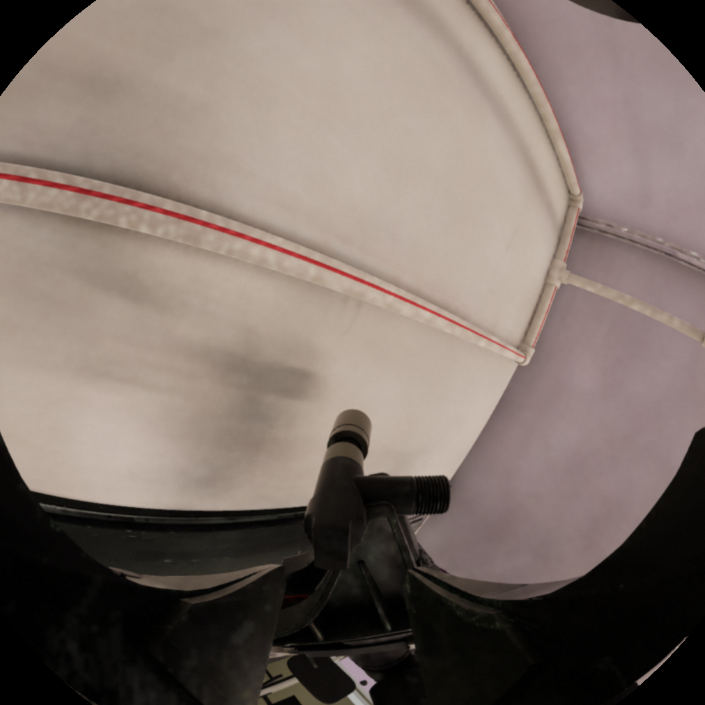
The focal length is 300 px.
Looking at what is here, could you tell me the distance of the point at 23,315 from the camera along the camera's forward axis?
0.329 ft

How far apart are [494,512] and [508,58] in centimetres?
84.6

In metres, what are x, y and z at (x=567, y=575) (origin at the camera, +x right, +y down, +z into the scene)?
(0.461, 0.479, 0.402)

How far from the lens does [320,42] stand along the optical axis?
0.434 feet

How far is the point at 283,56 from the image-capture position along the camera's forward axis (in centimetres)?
12.7

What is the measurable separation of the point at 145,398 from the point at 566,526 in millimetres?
738

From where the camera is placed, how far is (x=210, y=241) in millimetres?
142

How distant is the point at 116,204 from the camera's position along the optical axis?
0.10 m

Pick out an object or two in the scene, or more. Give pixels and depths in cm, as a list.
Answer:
- black t-shaped fitting (339, 507): 10.8 cm

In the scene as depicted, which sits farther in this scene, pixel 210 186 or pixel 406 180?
pixel 406 180

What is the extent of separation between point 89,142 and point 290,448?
0.29 meters

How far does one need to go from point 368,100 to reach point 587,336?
0.64m

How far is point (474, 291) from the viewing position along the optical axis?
35.9 cm

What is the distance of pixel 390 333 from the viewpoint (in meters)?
0.29

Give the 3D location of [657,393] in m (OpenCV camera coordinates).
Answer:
(0.626, 0.083, 0.387)

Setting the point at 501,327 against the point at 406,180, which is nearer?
the point at 406,180

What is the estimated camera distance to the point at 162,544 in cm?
22.1

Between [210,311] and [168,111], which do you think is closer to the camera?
[168,111]
